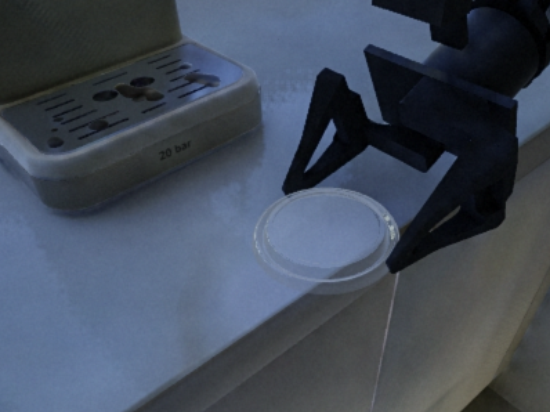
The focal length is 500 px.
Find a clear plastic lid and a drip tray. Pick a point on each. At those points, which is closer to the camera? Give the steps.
Clear plastic lid: at (300, 232), depth ~ 29.5 cm
Drip tray: at (227, 73), depth ~ 39.9 cm
Depths: 29.5 < 39.9
Closer to the camera: clear plastic lid
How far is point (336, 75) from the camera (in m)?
0.307
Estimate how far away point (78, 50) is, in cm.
39.5
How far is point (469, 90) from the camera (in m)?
0.271
